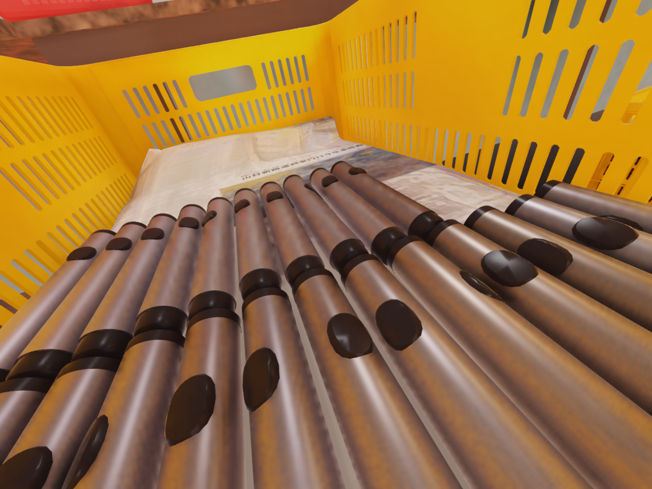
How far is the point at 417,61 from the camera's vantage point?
237 mm

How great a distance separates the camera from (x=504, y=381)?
0.071 meters

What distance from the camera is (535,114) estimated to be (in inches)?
6.38

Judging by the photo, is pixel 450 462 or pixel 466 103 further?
pixel 466 103

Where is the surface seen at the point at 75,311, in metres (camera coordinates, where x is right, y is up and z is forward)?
(-0.132, -0.035, 0.123)

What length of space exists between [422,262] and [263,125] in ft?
1.375

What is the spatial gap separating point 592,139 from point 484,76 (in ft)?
0.294

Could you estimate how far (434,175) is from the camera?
22.7 centimetres

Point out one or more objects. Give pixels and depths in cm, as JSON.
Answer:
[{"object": "yellow crate", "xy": [483, 44], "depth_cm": 17.7}]

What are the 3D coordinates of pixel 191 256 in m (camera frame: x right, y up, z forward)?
(-0.089, -0.008, 0.155)

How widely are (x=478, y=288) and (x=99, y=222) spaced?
0.354 meters

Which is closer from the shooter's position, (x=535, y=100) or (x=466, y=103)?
(x=535, y=100)

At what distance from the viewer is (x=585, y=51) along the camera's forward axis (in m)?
0.131

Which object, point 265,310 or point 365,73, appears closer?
point 265,310

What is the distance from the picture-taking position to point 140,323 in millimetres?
107

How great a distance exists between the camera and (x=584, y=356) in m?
0.071

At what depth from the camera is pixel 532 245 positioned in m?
0.104

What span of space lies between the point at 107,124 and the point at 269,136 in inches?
9.15
